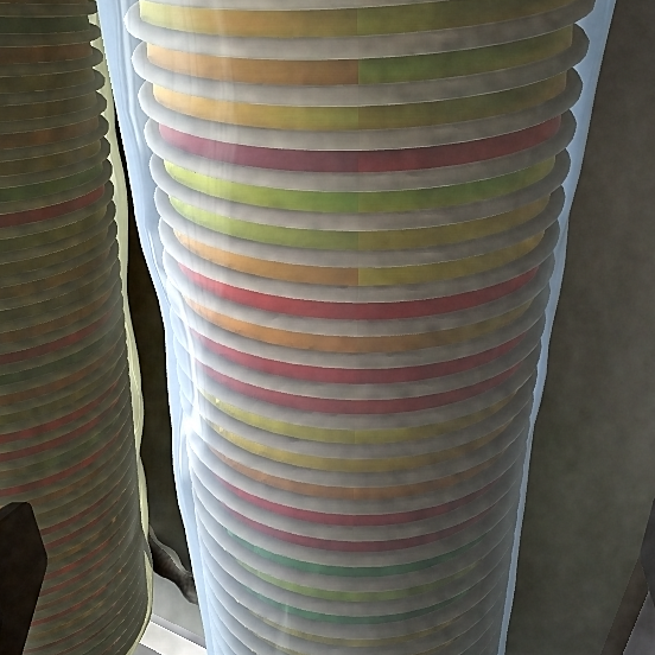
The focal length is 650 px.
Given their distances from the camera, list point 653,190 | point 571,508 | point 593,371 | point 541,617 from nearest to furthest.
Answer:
1. point 653,190
2. point 593,371
3. point 571,508
4. point 541,617

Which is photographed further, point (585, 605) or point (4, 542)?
point (585, 605)

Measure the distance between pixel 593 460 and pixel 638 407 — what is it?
24 mm

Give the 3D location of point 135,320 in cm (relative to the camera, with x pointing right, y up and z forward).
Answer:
(-7.7, 0.3, 26.4)

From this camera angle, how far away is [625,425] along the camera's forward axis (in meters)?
0.194

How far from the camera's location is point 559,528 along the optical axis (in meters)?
0.218

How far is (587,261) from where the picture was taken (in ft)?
0.589

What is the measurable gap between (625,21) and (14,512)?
0.538ft

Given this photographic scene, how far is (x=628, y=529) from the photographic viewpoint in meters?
0.207

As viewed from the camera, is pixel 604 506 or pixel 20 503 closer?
pixel 20 503

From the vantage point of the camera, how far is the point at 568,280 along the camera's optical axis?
18.4cm

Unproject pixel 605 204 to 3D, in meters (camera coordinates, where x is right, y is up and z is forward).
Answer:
(0.073, 0.032, 0.172)

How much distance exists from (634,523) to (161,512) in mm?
202

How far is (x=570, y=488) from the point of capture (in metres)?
0.210

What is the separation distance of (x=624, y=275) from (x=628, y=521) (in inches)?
3.21

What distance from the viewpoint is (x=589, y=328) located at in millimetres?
187

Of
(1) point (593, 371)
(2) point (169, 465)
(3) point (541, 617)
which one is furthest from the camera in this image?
(2) point (169, 465)

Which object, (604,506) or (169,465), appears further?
(169,465)

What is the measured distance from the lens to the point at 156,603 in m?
0.341

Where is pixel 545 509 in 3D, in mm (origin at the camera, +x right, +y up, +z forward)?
(72, -60, 217)

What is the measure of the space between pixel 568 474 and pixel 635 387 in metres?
0.038

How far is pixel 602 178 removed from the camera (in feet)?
0.556
